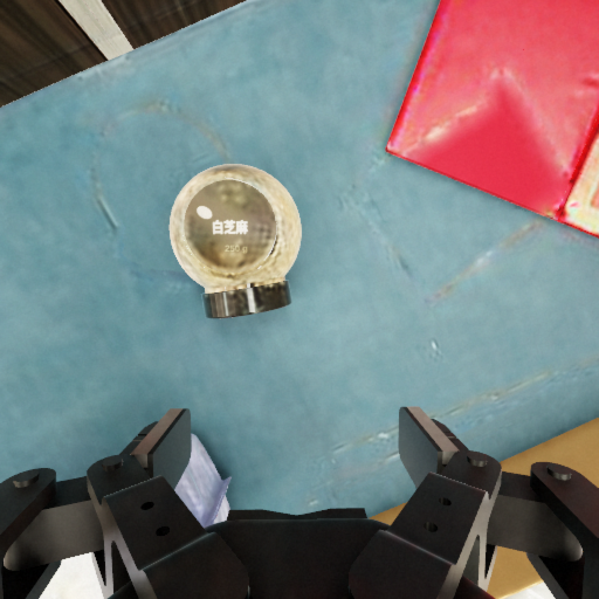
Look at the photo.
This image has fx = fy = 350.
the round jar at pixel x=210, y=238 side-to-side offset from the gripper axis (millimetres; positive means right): -54
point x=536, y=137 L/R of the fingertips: right
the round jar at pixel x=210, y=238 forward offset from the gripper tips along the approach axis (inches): 3.4
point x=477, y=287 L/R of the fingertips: right
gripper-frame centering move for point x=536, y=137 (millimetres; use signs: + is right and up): 201, 173
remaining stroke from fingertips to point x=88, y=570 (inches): 2.5
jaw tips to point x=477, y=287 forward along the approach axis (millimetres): 164
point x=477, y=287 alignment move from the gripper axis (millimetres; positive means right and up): 162, 48
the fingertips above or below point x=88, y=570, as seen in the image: above
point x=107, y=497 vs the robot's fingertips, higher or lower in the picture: lower
